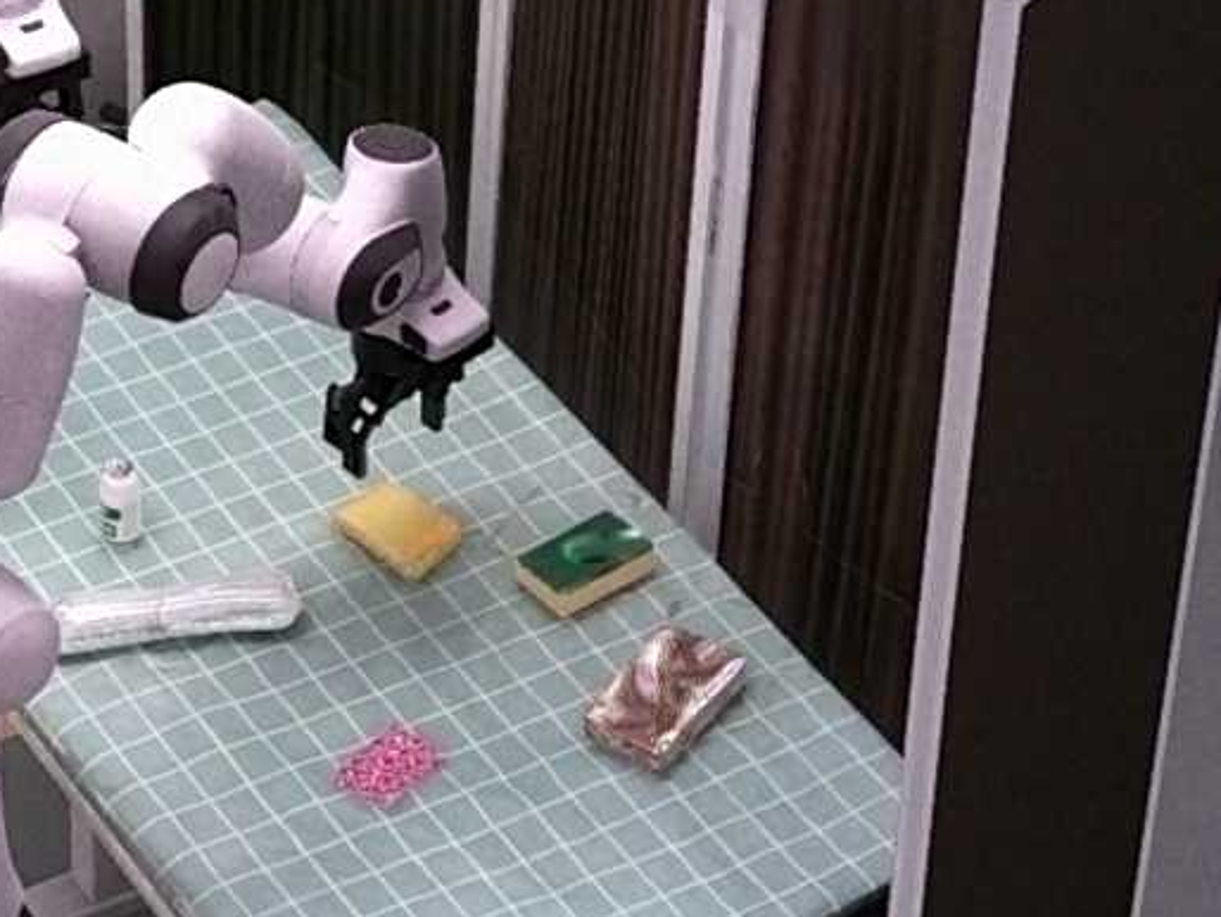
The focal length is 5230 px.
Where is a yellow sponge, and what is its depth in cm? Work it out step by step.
Pixel: (393, 533)
Endpoints: (356, 499), (444, 557)
Size in pixels = √((444 - 356)² + (557 - 499)²) = 105 px
Actual size ≈ 9.7 cm
Distance from the camera = focal length · actual size / size in pixels = 5230 · 9.7 / 105 = 483.2 cm
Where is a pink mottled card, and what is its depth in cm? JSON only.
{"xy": [367, 775], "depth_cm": 436.9}
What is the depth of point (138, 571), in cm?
458.6
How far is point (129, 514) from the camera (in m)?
4.584
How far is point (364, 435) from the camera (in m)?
4.492
